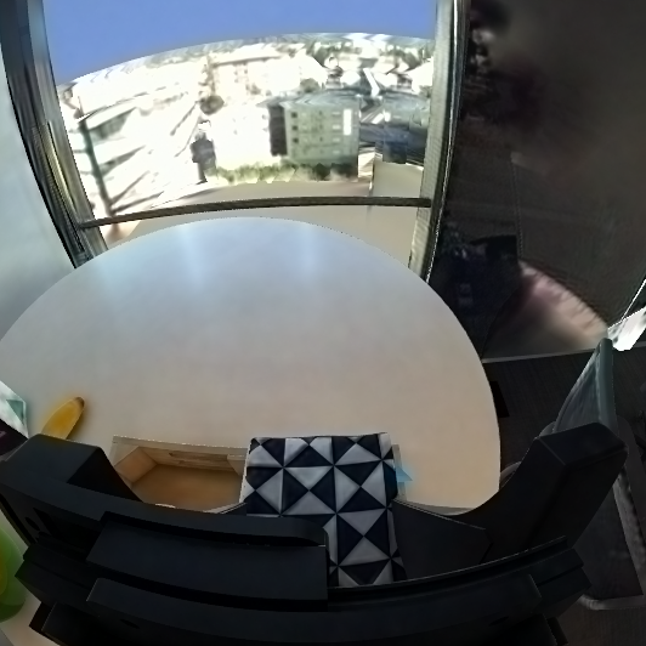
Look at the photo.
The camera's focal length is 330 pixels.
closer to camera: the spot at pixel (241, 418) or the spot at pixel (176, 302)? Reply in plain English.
The spot at pixel (241, 418) is closer.
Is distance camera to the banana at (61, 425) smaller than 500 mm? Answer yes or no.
Yes.
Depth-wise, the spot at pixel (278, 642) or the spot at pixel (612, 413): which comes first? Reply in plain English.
The spot at pixel (278, 642) is in front.
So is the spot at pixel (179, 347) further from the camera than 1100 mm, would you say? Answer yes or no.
No.
